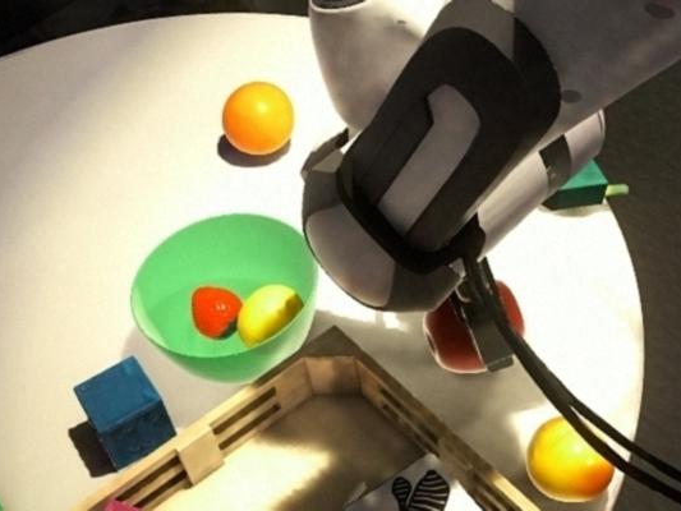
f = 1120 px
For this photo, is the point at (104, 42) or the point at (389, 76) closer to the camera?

the point at (389, 76)

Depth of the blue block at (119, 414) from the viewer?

0.852m

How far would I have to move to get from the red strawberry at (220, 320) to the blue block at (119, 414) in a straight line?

0.121m

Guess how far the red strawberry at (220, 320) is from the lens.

0.923m

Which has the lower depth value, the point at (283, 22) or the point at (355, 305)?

the point at (355, 305)

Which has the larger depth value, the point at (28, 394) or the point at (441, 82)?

the point at (28, 394)

